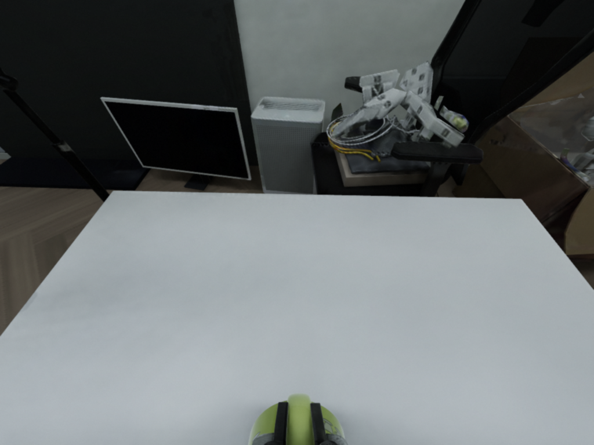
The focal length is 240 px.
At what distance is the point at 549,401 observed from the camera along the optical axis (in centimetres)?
25.8

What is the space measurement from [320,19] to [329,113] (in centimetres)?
44.2

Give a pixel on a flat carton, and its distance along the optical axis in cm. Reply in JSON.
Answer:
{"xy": [379, 179], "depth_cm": 86.1}

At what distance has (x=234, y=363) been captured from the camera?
0.285m

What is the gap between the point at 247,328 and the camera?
12.19 inches

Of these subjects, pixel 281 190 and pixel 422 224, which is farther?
pixel 281 190

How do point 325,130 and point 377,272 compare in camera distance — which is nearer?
point 377,272

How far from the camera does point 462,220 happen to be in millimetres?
422

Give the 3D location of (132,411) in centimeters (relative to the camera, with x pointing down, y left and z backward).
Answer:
(20.4, 17.8, -25.6)

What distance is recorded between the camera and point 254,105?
4.630 ft

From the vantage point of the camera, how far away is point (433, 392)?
26.5cm

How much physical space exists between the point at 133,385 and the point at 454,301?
0.416m

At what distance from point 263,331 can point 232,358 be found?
4.6 centimetres

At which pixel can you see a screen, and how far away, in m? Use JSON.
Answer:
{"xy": [165, 124], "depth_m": 1.230}

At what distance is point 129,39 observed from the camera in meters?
1.182

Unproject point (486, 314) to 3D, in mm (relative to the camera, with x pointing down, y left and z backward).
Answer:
(123, -254, -318)

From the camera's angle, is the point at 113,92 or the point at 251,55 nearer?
the point at 251,55

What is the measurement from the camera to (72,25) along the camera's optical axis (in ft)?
3.788

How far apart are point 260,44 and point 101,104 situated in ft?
3.450
